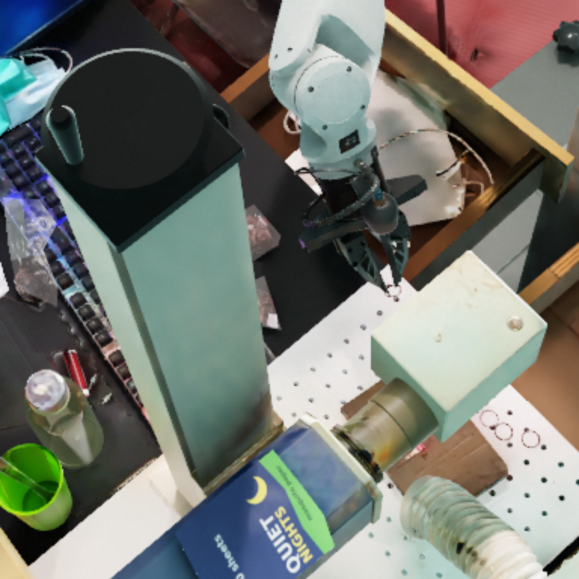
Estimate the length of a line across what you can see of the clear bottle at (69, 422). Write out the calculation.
Physical span ≈ 6.3 cm
Edges: (40, 442), (91, 409)
Apparent span = √((91 - 40)² + (442 - 409)²) = 61 px
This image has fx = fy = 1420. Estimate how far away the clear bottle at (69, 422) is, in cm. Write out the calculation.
Depth = focal length · physical span / apparent span = 1420 · 6.3 / 61 = 146.7 cm
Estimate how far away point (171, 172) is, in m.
0.789
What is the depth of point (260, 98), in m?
1.924
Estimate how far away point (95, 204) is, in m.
0.820
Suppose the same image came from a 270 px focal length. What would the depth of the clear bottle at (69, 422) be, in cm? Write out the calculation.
Depth = focal length · physical span / apparent span = 270 · 6.3 / 61 = 27.9 cm
